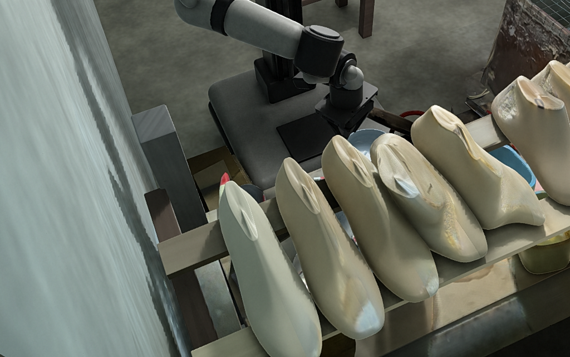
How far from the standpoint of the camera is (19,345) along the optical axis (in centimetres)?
25.5

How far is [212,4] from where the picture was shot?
81.0 centimetres

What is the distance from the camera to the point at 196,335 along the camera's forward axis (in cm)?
70.5

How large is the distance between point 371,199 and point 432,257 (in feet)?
0.35

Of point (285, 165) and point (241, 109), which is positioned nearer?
point (285, 165)

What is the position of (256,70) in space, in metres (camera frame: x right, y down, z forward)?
(-0.089, -0.336, 1.666)

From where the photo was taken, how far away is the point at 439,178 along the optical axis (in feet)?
2.37

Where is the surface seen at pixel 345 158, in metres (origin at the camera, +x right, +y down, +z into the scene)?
(0.080, -0.027, 0.712)

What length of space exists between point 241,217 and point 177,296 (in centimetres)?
16.1

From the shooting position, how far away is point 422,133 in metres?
0.77

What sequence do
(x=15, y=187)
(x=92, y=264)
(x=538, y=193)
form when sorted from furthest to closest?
(x=538, y=193) → (x=92, y=264) → (x=15, y=187)

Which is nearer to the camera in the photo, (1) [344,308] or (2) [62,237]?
(2) [62,237]

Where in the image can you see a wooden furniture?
(368, 21)

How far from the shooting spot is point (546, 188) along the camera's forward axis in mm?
736

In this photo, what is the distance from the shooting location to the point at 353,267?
0.66 meters

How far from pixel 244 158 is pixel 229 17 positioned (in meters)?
0.79

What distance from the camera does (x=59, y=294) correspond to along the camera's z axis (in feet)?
1.13

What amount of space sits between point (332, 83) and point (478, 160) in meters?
0.26
